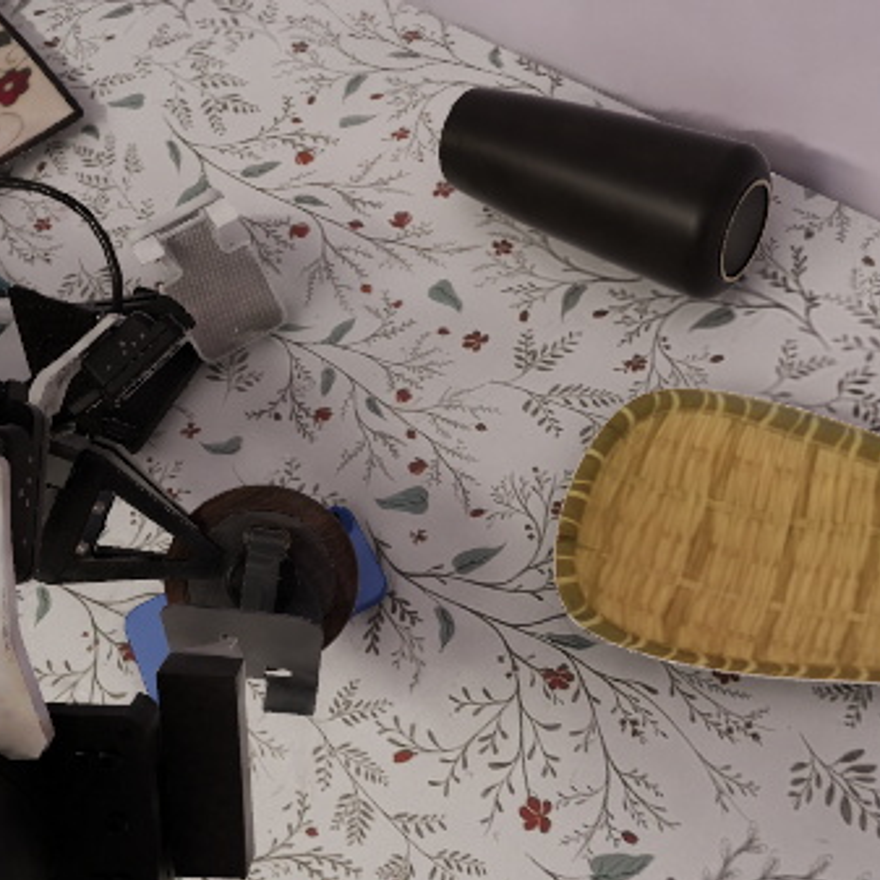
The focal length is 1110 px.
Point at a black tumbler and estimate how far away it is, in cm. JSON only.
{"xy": [648, 225], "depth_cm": 66.6}
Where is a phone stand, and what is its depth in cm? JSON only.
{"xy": [296, 539], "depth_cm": 56.1}
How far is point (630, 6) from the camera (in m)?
0.756
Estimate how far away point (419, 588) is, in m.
0.650
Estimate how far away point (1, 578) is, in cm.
27.2
